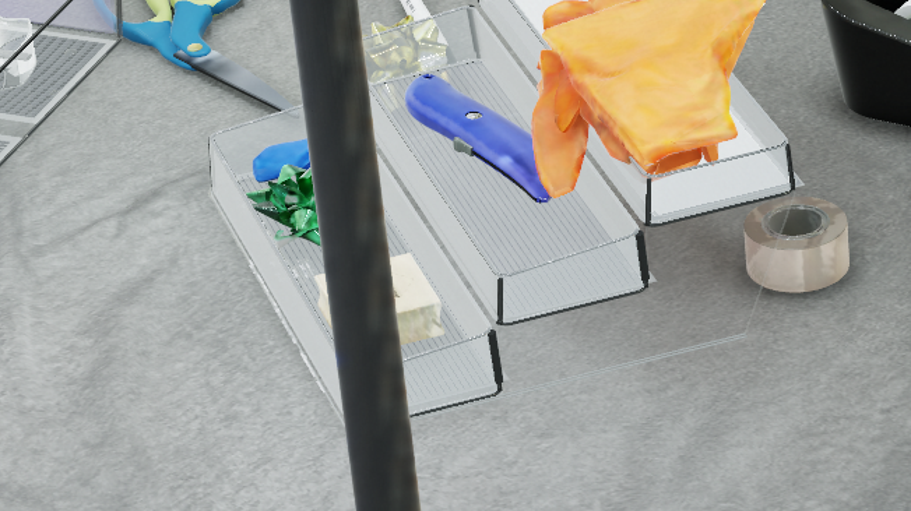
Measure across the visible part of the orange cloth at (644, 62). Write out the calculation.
True size ~ 10.8 cm
Edge pixels: (536, 87), (745, 39)
Apparent size = sqrt((745 - 536)**2 + (87 - 39)**2) = 214 px
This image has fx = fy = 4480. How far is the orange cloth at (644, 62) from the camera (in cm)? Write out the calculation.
Depth = focal length * true size / apparent size = 4480 * 10.8 / 214 = 226.1 cm
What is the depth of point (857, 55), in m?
2.299
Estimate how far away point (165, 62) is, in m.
2.461
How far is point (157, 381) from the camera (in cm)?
217.8
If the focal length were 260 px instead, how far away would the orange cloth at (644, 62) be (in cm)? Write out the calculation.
Depth = focal length * true size / apparent size = 260 * 10.8 / 214 = 13.1 cm
